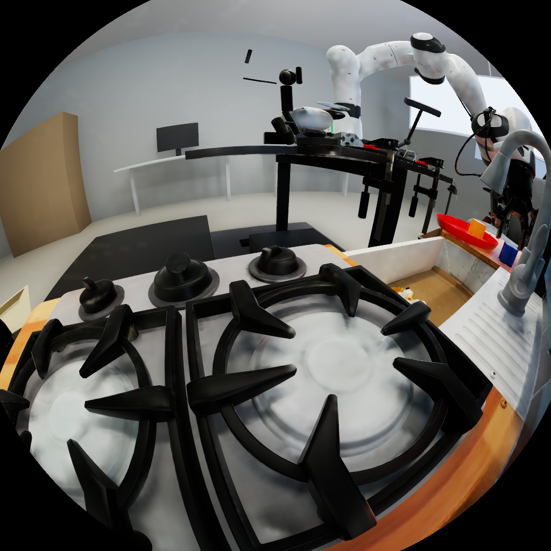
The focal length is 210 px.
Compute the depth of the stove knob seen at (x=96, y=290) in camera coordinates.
4.8 inches.
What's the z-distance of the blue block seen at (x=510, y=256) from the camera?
8.7 inches.
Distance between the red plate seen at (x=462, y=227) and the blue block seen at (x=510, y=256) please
8.3 inches.
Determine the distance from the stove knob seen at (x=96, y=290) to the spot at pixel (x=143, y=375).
4.0 inches.
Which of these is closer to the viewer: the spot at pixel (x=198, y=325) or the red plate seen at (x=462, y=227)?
The spot at pixel (x=198, y=325).
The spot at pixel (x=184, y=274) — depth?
5.2 inches.
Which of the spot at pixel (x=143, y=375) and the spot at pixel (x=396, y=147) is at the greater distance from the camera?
The spot at pixel (x=396, y=147).
